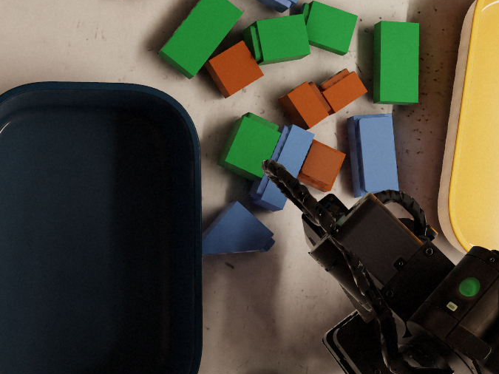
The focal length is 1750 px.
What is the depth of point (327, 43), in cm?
138.0
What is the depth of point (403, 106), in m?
1.410
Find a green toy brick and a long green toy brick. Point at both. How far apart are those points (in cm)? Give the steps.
Green toy brick: pixel (253, 142), depth ≈ 134.0 cm
Long green toy brick: pixel (397, 80), depth ≈ 138.5 cm
Offset in the image plane ≈ 12.1 cm
Depth offset = 138.5 − 134.0 = 4.5 cm
Straight-line distance = √(offset in the image plane² + depth offset²) = √(12.1² + 4.5²) = 12.9 cm
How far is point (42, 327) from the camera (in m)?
1.312
